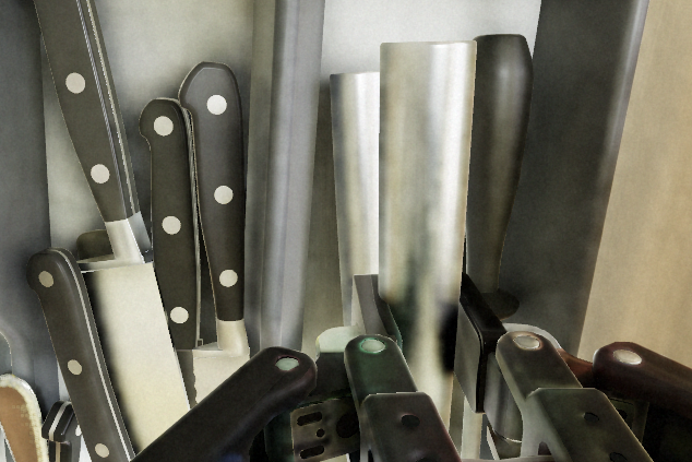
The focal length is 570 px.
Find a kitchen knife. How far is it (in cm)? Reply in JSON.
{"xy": [71, 350], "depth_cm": 22.9}
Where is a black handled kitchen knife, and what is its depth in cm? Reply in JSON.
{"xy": [217, 169], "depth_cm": 21.4}
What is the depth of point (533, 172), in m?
0.224
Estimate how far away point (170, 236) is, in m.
0.226
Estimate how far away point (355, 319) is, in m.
0.155
